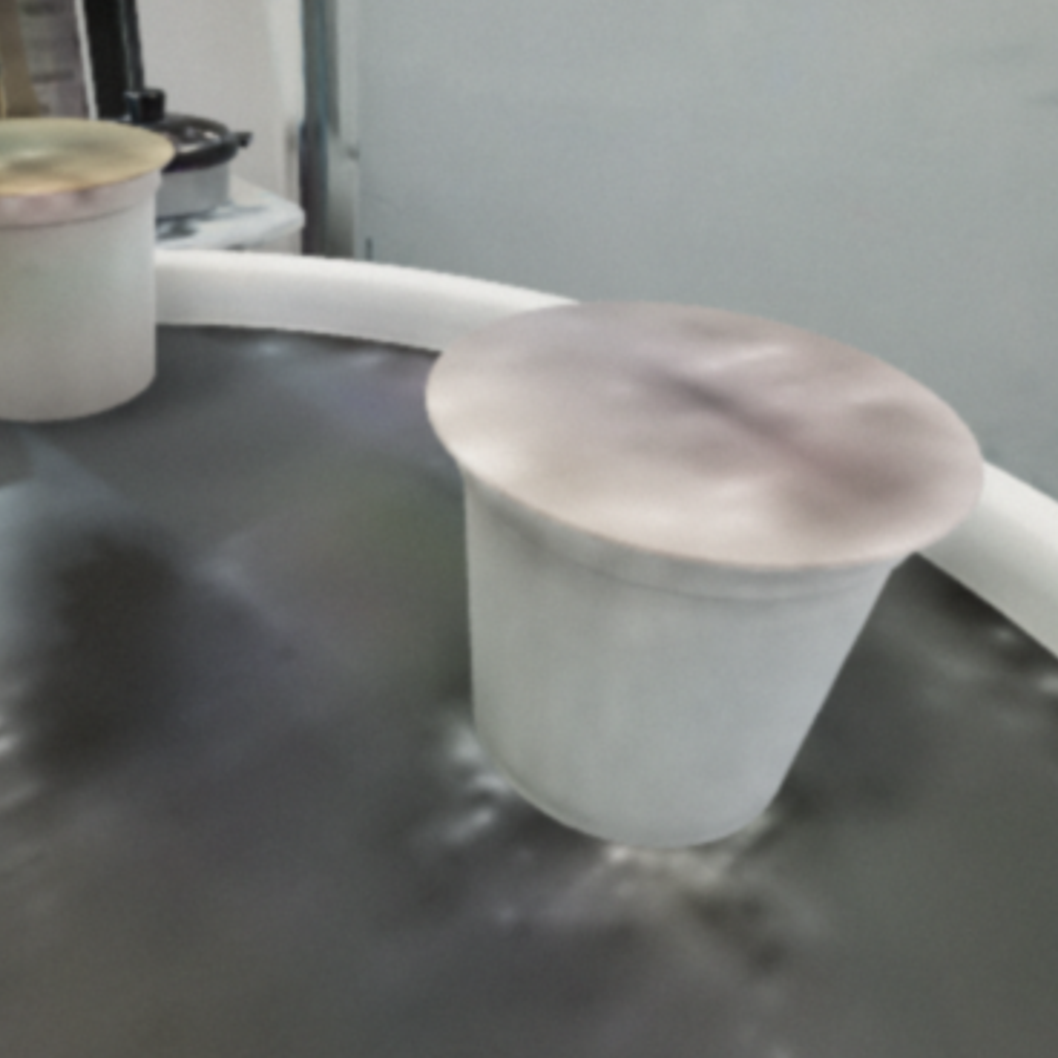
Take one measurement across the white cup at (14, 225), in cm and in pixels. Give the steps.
True size ~ 5.7 cm
Endpoints: (14, 117), (14, 419)
Size in the image = 419 - 117 = 302 px
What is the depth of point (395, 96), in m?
1.13
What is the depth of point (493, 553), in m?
0.09
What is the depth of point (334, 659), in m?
0.12
